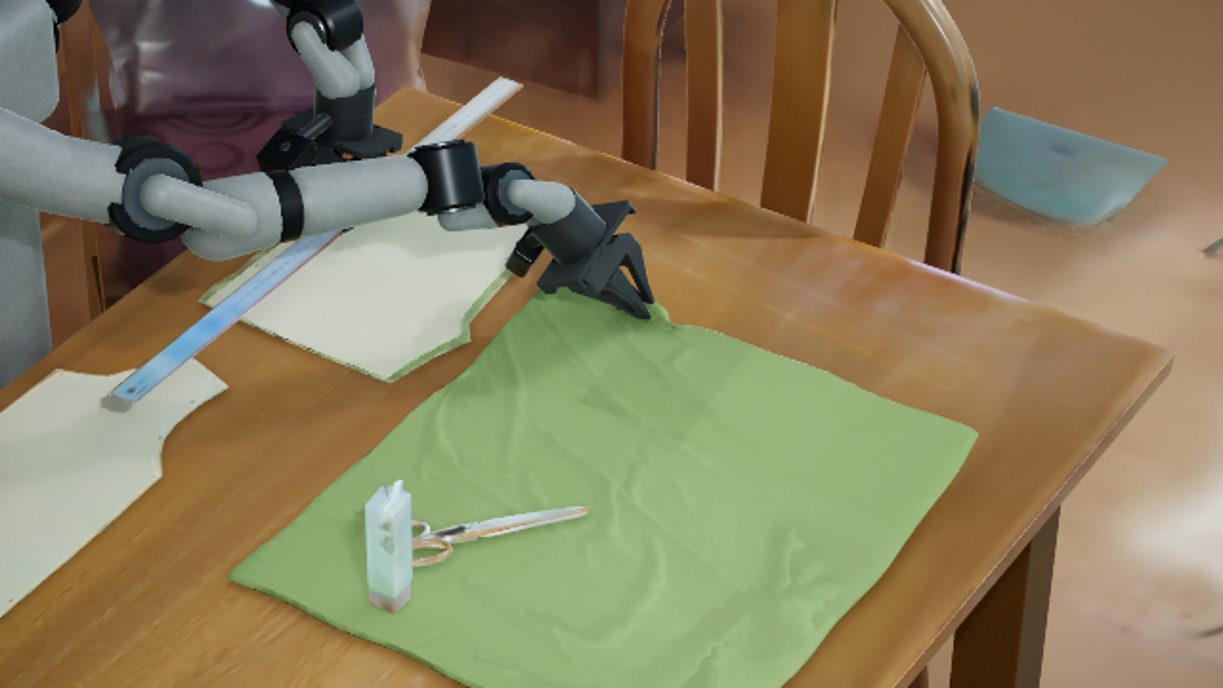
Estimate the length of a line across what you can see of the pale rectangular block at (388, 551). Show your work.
Actual size ~ 10.0 cm
Edges: (387, 483), (390, 597)
Size in the image = sqrt((390 - 387)**2 + (597 - 483)**2) = 114 px
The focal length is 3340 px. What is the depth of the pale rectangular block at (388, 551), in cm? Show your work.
Distance from the camera = focal length * actual size / size in the image = 3340 * 10.0 / 114 = 293.0 cm
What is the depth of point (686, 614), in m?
2.843
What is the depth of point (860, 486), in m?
2.971
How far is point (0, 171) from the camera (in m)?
2.810
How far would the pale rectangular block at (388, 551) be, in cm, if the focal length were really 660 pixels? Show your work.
Distance from the camera = focal length * actual size / size in the image = 660 * 10.0 / 114 = 57.9 cm
